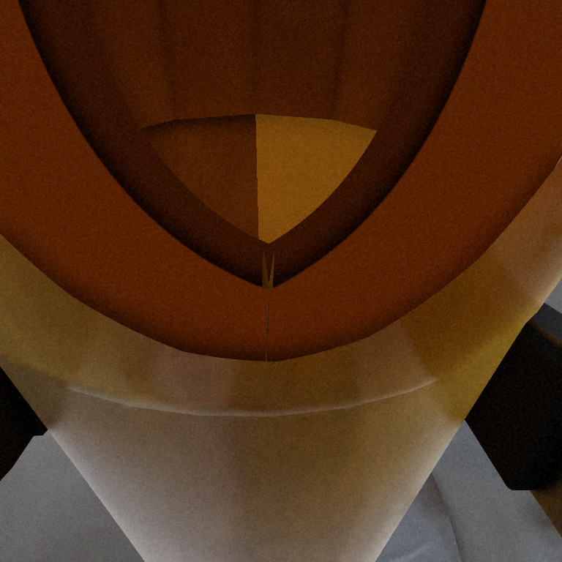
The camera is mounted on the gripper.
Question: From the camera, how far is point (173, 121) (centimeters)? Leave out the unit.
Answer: 7.2

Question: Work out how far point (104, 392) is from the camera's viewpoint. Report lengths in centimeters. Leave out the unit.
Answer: 2.1

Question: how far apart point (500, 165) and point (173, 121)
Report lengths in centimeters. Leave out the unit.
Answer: 6.9

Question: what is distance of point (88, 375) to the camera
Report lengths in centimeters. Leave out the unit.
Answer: 2.0

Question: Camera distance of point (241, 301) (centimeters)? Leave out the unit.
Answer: 1.9

